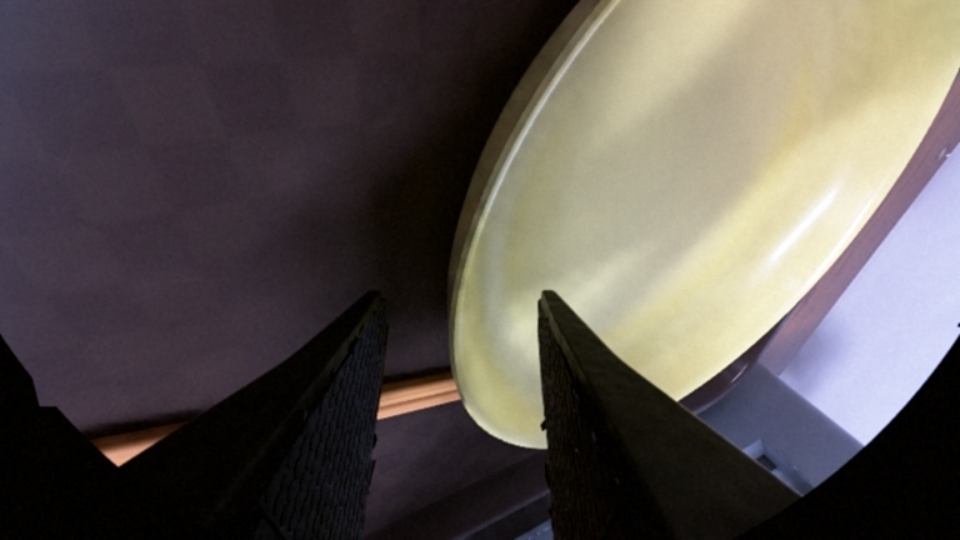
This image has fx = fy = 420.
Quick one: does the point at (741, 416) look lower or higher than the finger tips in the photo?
Lower
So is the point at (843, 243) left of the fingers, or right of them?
Right
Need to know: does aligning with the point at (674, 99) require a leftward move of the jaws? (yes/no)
No
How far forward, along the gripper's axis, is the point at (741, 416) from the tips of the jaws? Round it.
8 cm
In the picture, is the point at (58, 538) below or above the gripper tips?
Below
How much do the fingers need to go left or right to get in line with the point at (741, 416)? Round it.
Right by 18 cm
